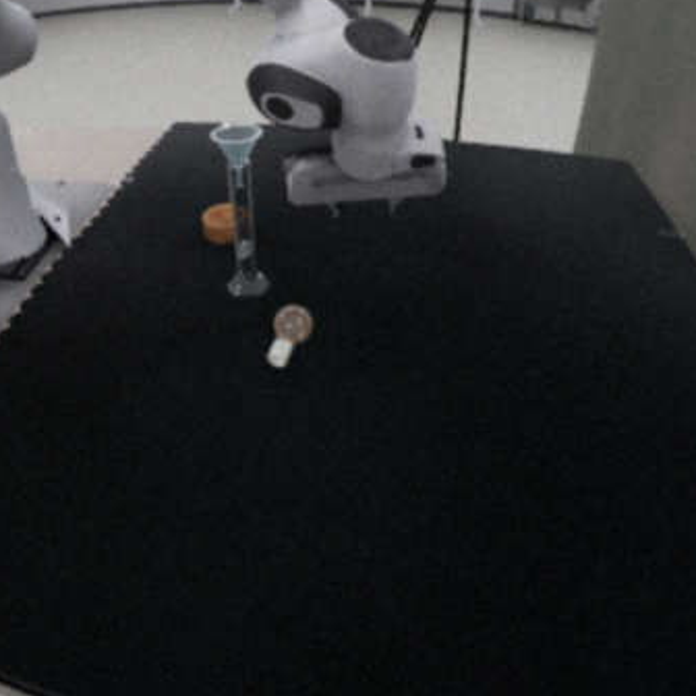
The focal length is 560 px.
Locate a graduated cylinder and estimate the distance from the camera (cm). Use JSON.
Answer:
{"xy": [247, 278], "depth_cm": 76.8}

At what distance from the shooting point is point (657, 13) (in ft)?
3.605

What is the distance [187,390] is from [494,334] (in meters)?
0.404

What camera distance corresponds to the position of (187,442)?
1.945 feet

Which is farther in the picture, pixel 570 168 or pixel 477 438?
pixel 570 168

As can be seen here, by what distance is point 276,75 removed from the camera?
1.637 feet

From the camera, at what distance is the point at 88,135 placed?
1.195 meters

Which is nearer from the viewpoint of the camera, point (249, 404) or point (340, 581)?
point (340, 581)

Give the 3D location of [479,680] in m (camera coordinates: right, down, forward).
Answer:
(0.112, 0.292, 0.418)

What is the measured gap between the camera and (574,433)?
61.5 cm

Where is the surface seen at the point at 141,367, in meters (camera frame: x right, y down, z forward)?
(-0.258, 0.029, 0.668)

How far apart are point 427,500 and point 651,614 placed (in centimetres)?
26.1

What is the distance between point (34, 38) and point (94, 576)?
0.707 m

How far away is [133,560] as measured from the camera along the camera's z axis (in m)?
0.486

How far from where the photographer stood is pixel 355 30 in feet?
1.529

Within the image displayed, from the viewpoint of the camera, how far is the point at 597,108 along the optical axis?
1.588 metres

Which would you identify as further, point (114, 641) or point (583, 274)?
point (583, 274)

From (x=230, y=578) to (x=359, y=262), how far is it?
0.518 m
